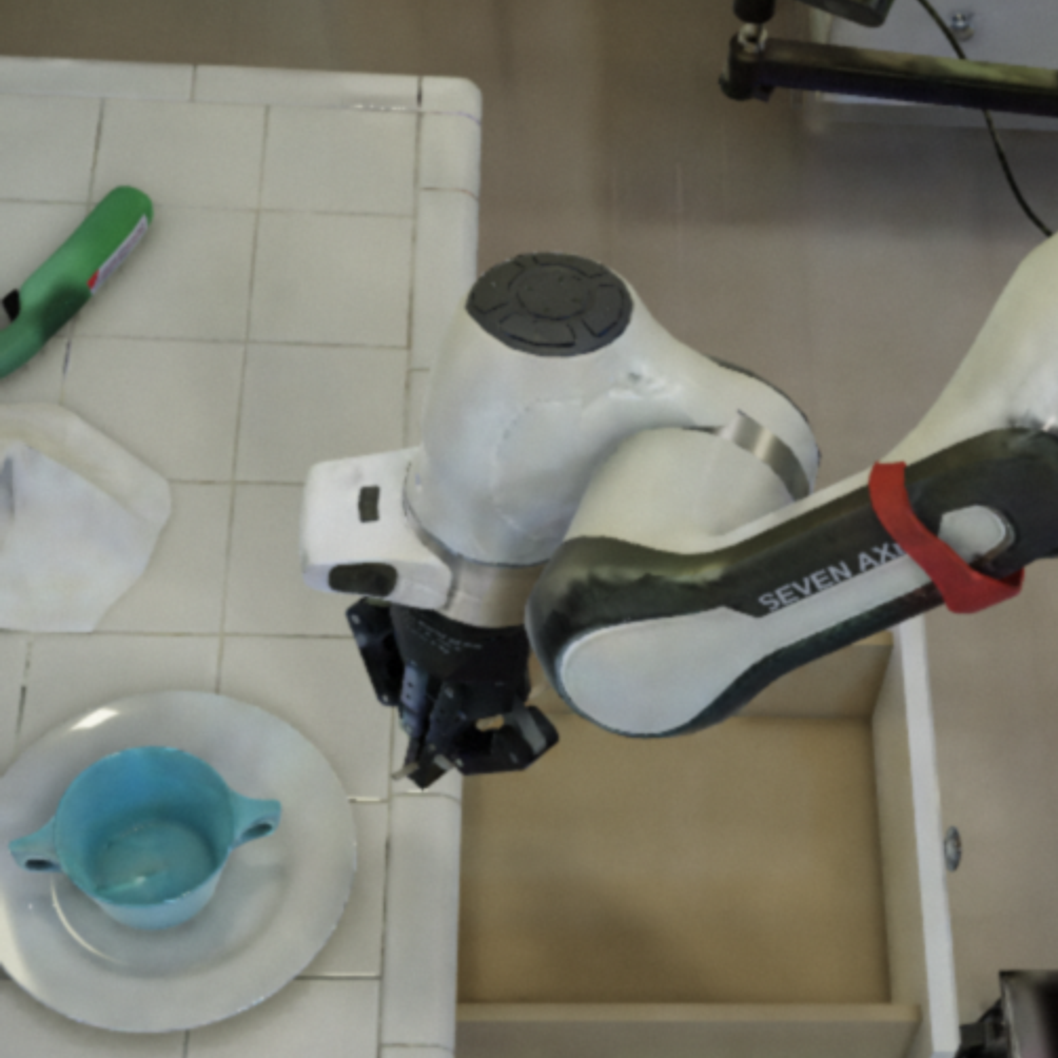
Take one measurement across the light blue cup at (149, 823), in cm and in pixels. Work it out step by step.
Physical size ≈ 9.9 cm
Edges: (103, 909), (188, 752)
Size in the image = √((188 - 103)² + (909 - 752)²) = 179 px
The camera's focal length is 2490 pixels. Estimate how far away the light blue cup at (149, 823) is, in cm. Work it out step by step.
Depth = focal length · physical size / size in the image = 2490 · 9.9 / 179 = 137.7 cm
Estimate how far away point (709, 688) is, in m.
1.03
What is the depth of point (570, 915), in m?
1.65
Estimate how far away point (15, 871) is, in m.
1.39
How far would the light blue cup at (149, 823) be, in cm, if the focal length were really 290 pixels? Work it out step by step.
Depth = focal length · physical size / size in the image = 290 · 9.9 / 179 = 16.0 cm
